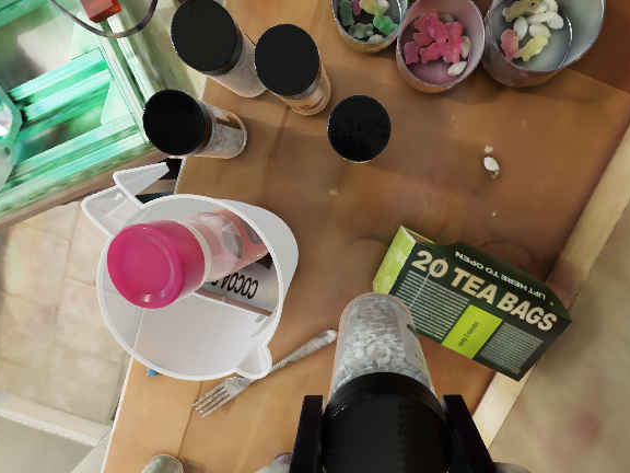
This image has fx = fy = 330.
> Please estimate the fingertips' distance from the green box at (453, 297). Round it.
roughly 6 in
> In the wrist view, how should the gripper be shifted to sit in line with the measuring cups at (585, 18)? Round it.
right 7 in, up 8 in
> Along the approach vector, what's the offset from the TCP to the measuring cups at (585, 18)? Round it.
roughly 7 in
